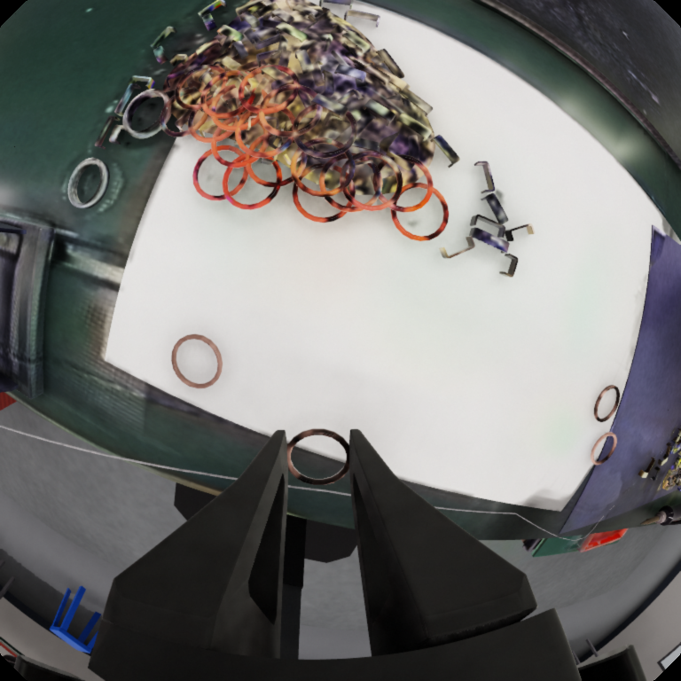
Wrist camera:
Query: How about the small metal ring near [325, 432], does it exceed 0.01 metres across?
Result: yep
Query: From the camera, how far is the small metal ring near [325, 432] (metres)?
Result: Somewhere near 0.104 metres.
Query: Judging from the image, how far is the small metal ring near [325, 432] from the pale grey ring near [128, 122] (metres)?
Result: Approximately 0.158 metres.
